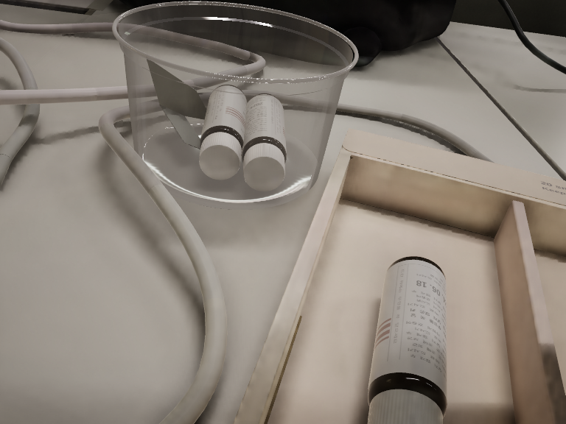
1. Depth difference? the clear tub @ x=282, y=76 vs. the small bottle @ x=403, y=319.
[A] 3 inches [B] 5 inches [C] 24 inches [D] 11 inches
[B]
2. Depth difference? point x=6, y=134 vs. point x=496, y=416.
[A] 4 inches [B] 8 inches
[A]
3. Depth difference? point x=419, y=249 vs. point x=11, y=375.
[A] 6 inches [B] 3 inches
[B]
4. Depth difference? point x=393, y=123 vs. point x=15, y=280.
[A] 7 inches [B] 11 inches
[A]
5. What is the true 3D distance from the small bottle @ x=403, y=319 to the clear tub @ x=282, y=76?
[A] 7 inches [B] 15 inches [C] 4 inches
[A]
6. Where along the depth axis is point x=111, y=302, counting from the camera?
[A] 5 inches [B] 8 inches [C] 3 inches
[B]
